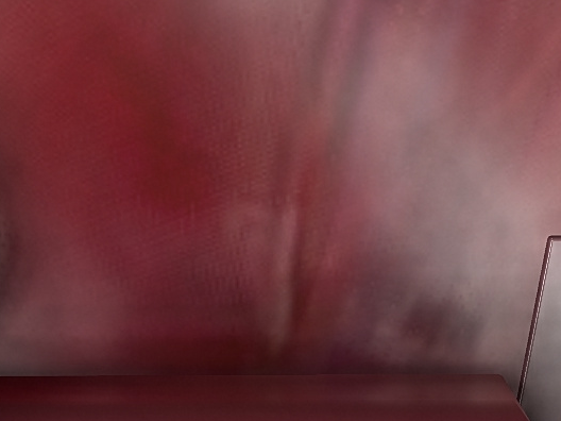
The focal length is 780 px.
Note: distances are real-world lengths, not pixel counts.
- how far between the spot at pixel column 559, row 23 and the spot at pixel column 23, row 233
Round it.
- about 0.05 metres
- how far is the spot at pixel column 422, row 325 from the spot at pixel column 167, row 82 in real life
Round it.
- about 0.03 metres
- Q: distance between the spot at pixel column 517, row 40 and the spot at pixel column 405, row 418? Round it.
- about 0.03 metres
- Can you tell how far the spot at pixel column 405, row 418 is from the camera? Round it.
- about 0.07 metres
